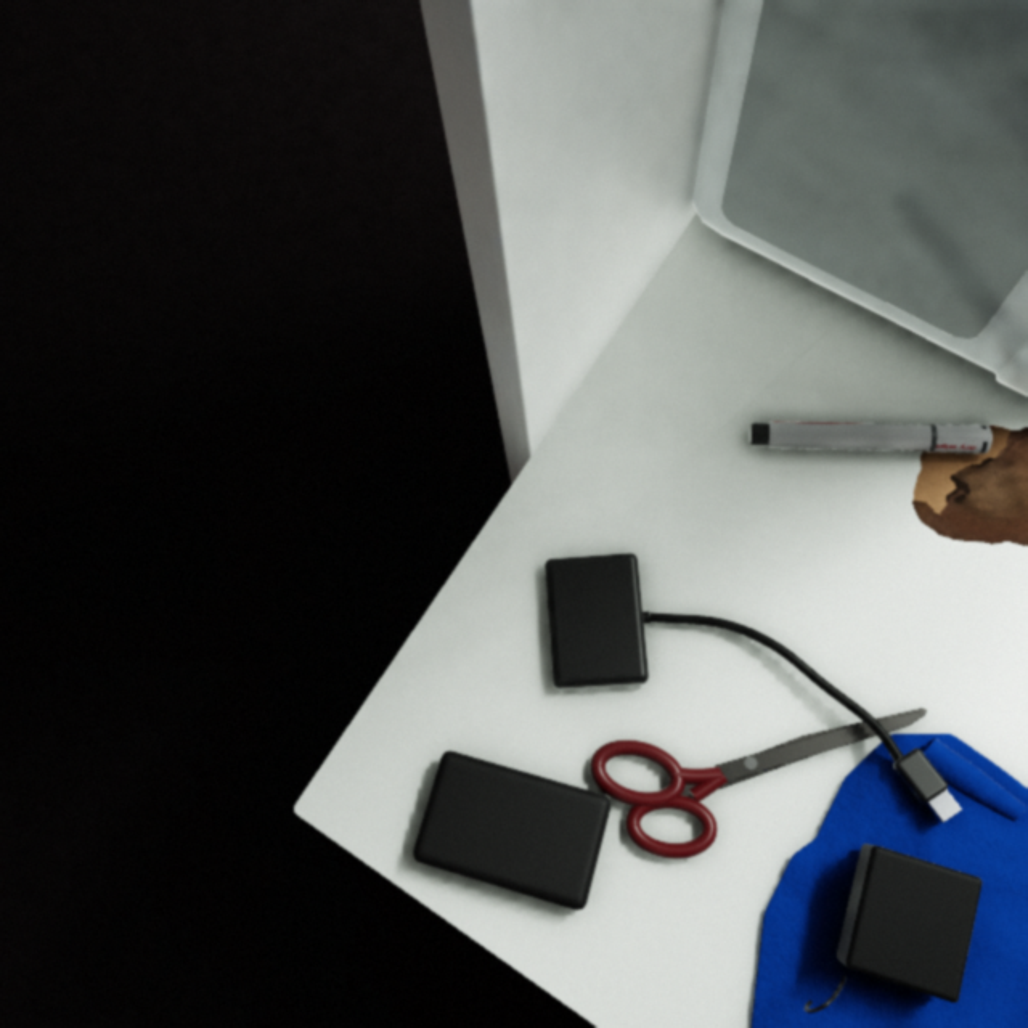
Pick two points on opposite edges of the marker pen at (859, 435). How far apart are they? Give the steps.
Actual size ~ 13.5 cm
Opposite edges: (748, 432), (992, 439)
Size in the image = sqrt((992 - 748)**2 + (439 - 432)**2) = 244 px
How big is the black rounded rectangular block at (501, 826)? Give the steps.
Actual size ~ 9.2 cm
Opposite edges: (427, 805), (598, 855)
Size in the image = sqrt((598 - 427)**2 + (855 - 805)**2) = 178 px
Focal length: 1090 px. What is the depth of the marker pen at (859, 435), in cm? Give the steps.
Distance = focal length * actual size / size in the image = 1090 * 13.5 / 244 = 60.3 cm
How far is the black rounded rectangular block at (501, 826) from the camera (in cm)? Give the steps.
Distance = focal length * actual size / size in the image = 1090 * 9.2 / 178 = 56.3 cm
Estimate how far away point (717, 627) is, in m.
0.60
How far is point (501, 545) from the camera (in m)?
0.63
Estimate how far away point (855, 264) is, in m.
0.60
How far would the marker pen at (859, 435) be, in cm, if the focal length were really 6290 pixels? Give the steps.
Distance = focal length * actual size / size in the image = 6290 * 13.5 / 244 = 348.0 cm
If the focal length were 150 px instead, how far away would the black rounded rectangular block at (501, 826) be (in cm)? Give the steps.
Distance = focal length * actual size / size in the image = 150 * 9.2 / 178 = 7.8 cm
